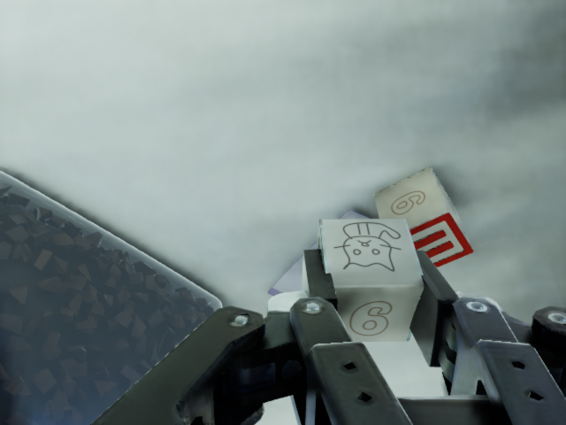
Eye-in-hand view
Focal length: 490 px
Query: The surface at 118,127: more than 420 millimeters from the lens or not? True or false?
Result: false
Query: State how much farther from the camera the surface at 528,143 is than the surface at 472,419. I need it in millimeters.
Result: 122 millimeters
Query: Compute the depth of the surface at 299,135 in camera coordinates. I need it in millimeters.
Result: 208 millimeters
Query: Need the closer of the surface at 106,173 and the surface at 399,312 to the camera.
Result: the surface at 399,312
